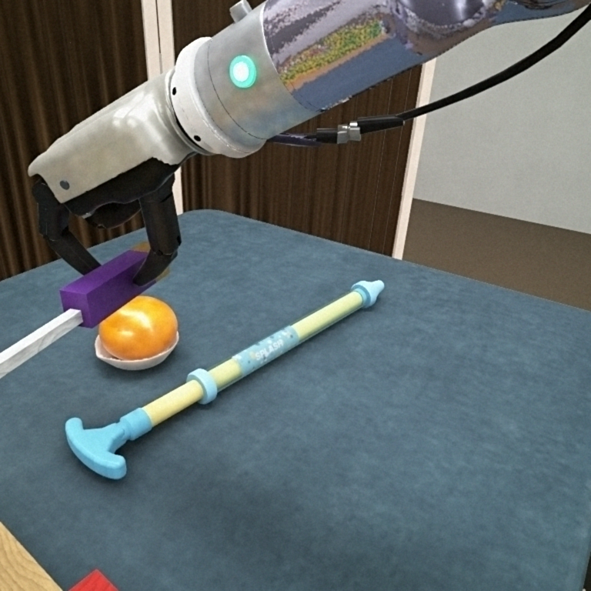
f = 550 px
1. Guess how far the spot at <95, 506> is from the lens. Give it in m. Return JSON.
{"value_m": 0.409}
2. The water gun located at <266, 349> vs the spot at <252, 212>, which is nearer the lens? Return JSON.
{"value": "water gun located at <266, 349>"}
3. Say which is nearer to the lens: the spot at <150, 75> or the spot at <549, 538>. Return JSON.
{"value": "spot at <549, 538>"}
4. The spot at <404, 143> is less than 2m from camera, true? Return JSON.
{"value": true}
5. dist the spot at <150, 75> to the spot at <252, 212>? Give it in m. Return JSON.
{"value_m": 0.337}
